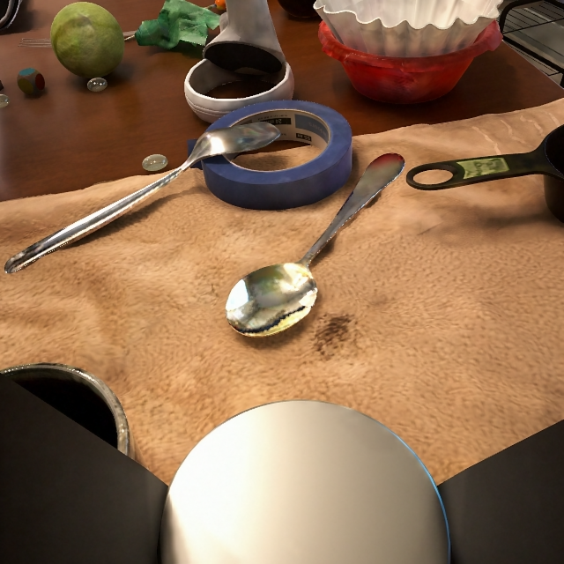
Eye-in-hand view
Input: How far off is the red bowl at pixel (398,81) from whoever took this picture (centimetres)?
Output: 44.7
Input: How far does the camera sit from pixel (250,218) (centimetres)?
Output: 36.8
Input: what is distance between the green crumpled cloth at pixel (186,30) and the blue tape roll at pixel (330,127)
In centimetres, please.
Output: 24.6
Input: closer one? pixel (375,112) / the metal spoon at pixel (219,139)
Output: metal spoon at pixel (219,139)
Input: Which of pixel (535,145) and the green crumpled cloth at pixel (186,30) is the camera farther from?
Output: green crumpled cloth at pixel (186,30)
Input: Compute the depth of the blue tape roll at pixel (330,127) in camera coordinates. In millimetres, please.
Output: 405
